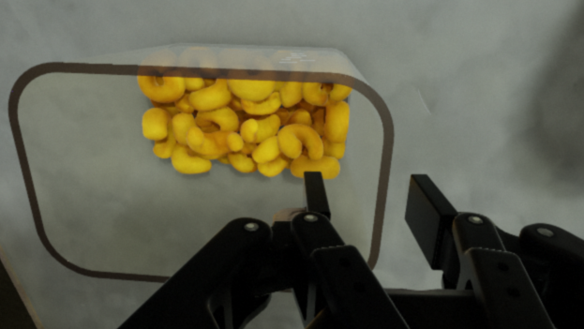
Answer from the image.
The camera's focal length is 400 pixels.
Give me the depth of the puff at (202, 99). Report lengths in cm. 26.2 cm
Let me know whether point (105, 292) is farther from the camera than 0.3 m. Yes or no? yes
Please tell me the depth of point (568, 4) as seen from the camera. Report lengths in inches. 10.5 in
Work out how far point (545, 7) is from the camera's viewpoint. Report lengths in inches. 10.6 in
